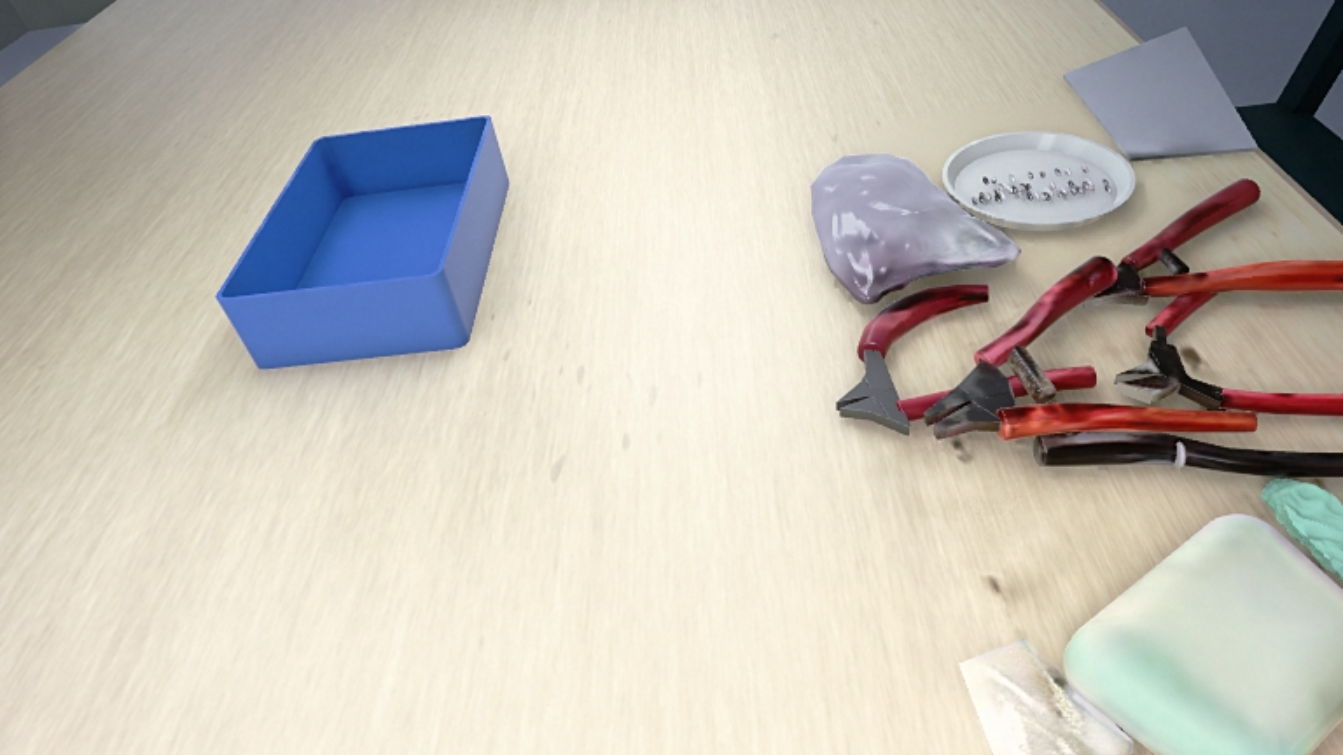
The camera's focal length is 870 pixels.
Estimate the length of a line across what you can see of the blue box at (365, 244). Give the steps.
Physical size ≈ 16.9 cm
Endpoints: (238, 261), (498, 228)
Apparent size = sqrt((498 - 238)^2 + (261 - 228)^2) = 262 px
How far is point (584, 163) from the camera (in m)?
0.70
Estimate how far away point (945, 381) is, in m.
0.46
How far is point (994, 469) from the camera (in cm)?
41.6
